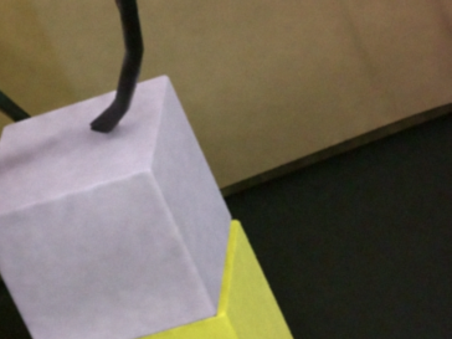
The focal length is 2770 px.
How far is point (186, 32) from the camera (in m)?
0.60
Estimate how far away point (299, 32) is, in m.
0.60
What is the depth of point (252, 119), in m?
0.61
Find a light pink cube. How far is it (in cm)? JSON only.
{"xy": [158, 237], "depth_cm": 50.4}
